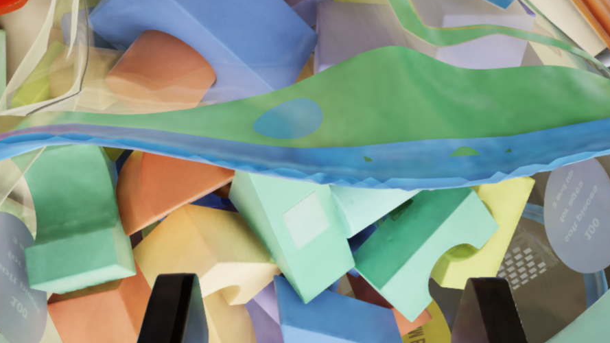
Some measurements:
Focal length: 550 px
As the crow flies, the green foam triangular block at (311, 243) to the blue foam triangular block at (329, 320) is forty-nine millimetres.
Behind the surface at (161, 295), at a greater camera distance, sits the green foam triangular block at (311, 243), by one hundred eighty-nine millimetres.
In camera coordinates, the small green arch at (424, 234) has a depth of two hundred ninety-four millimetres.
The z-distance from the camera to the blue foam triangular block at (329, 320) is three hundred two millimetres.
The camera's distance to the surface at (583, 254) comes out to two hundred seventy-four millimetres.
Out of the surface at (455, 156) and the surface at (264, 276), the one further from the camera is the surface at (264, 276).
